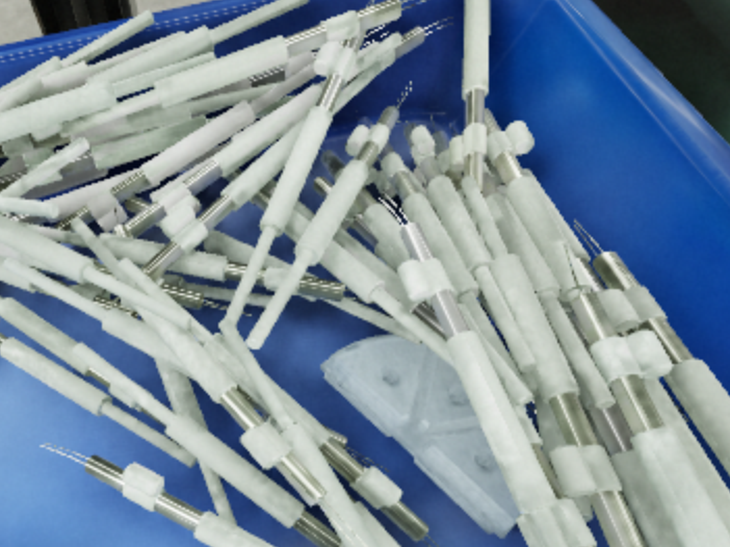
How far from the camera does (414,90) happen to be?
14.6cm

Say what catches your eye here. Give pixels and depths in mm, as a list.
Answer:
- white rod [313,529]: 73 mm

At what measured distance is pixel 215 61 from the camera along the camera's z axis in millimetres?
103

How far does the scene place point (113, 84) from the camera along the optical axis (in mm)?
97

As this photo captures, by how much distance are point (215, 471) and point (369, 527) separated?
2.6cm

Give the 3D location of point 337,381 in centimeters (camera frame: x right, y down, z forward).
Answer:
(-0.6, 2.1, 9.2)

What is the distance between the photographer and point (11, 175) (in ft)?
0.314

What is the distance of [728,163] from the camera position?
10.7cm

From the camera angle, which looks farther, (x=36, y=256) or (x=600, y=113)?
(x=600, y=113)

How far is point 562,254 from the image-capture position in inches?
3.75

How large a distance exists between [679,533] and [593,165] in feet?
0.242

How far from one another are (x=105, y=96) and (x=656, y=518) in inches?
4.38

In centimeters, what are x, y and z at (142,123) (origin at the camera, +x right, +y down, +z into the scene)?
(-4.9, -3.1, 10.6)

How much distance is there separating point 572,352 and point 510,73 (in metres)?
0.077

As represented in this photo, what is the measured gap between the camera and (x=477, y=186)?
108mm

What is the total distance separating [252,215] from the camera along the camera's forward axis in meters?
0.120
